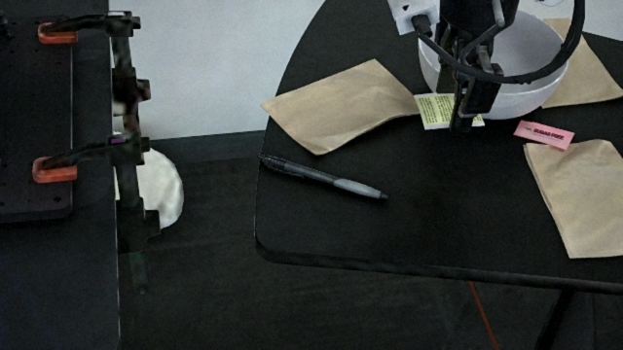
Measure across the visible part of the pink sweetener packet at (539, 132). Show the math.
Physical size ≈ 6.0 cm
Endpoints: (517, 126), (570, 141)
Apparent size = √((570 - 517)² + (141 - 126)²) = 55 px
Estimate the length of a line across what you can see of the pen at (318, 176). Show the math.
Physical size ≈ 14.5 cm
Endpoints: (257, 158), (387, 198)
Apparent size = √((387 - 257)² + (198 - 158)²) = 136 px
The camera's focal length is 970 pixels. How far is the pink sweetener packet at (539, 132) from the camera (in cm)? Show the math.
Depth = focal length · physical size / apparent size = 970 · 6.0 / 55 = 105.8 cm
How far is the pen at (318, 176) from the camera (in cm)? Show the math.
Depth = focal length · physical size / apparent size = 970 · 14.5 / 136 = 103.4 cm
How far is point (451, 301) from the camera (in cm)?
214.7
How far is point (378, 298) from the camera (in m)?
2.14
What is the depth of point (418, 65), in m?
1.17
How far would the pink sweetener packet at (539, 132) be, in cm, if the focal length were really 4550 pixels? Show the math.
Depth = focal length · physical size / apparent size = 4550 · 6.0 / 55 = 496.4 cm
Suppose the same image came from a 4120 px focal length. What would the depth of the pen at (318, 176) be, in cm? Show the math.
Depth = focal length · physical size / apparent size = 4120 · 14.5 / 136 = 439.3 cm
